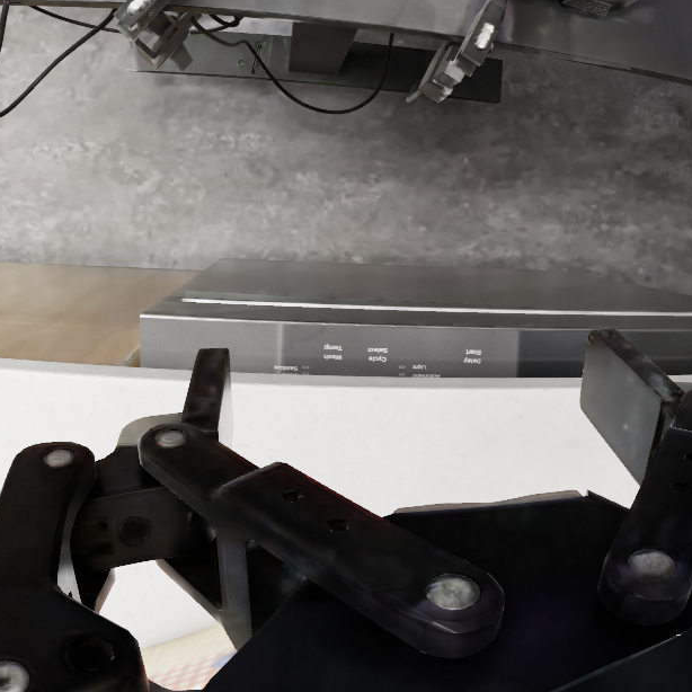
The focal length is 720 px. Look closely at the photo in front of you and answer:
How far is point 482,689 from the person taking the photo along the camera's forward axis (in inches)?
2.85

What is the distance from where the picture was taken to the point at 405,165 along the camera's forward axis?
126.8cm

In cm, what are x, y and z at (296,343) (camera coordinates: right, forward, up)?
(-3.3, 48.6, 0.2)

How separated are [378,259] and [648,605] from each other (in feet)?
4.066

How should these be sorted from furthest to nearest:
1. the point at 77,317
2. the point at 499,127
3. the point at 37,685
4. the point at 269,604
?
the point at 499,127 → the point at 77,317 → the point at 269,604 → the point at 37,685

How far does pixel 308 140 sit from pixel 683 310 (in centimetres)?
79.4

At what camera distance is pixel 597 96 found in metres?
1.271

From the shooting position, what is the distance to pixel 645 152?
4.278 feet

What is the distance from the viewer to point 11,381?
40.9 cm

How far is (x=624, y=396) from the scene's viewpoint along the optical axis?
150 millimetres

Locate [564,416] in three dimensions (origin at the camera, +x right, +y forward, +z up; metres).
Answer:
(0.141, 0.447, -0.047)

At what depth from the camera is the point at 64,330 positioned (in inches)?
22.51

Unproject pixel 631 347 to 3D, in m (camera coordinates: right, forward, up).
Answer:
(0.065, 0.155, -0.002)

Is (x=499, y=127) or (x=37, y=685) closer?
(x=37, y=685)

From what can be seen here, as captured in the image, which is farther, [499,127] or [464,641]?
[499,127]

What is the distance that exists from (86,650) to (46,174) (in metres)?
1.298

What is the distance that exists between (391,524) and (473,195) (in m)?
1.259

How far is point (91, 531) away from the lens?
0.112 metres

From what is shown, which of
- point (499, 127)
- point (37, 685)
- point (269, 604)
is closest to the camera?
point (37, 685)

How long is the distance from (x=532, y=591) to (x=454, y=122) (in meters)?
1.263

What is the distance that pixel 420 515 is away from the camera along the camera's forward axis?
10.3 centimetres

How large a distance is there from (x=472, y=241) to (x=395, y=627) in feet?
4.176
